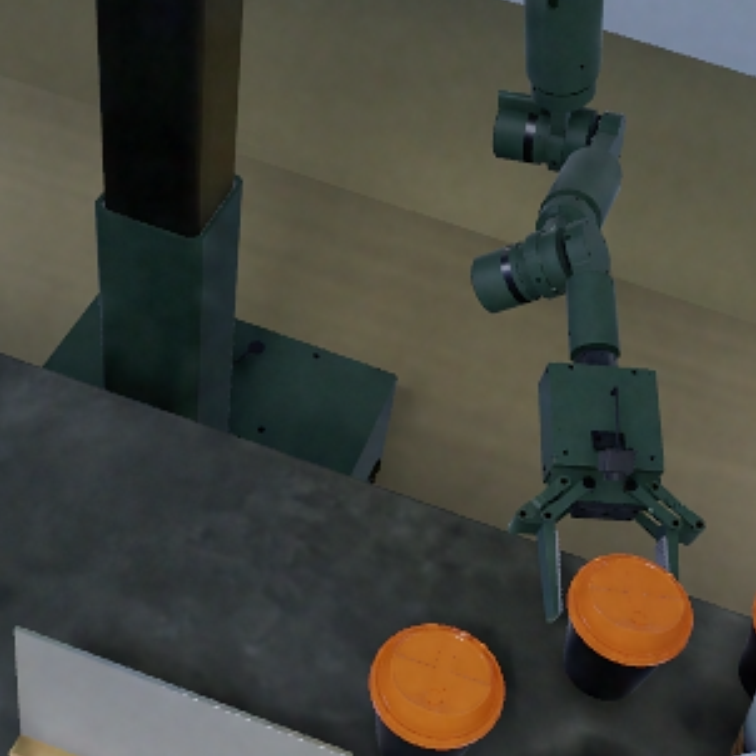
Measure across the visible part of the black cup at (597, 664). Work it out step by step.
Physical size ≈ 6.0 cm
Opposite edges: (565, 648), (638, 686)
Apparent size = √((638 − 565)² + (686 − 648)²) = 82 px
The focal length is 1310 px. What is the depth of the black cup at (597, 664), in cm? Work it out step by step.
Distance from the camera = focal length × physical size / apparent size = 1310 × 6.0 / 82 = 95.9 cm
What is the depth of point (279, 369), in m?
2.210
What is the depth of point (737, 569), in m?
2.476
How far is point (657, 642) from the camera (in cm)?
92.9
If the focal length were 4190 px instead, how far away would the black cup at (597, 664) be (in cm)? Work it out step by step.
Distance from the camera = focal length × physical size / apparent size = 4190 × 6.0 / 82 = 306.6 cm
